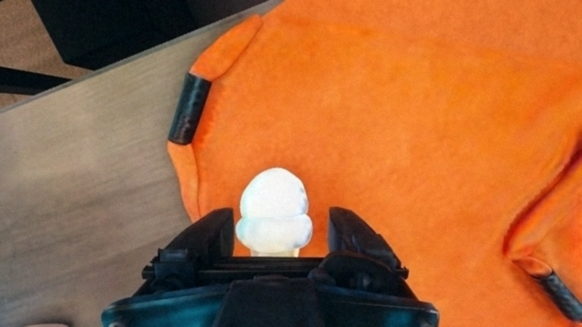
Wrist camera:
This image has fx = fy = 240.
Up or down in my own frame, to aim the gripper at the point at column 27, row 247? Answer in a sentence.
It's down in the gripper's frame.
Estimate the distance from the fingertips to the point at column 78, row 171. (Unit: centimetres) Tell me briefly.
13.4 centimetres from the fingertips.
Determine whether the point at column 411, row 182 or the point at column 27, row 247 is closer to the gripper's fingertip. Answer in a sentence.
The point at column 411, row 182 is nearest.
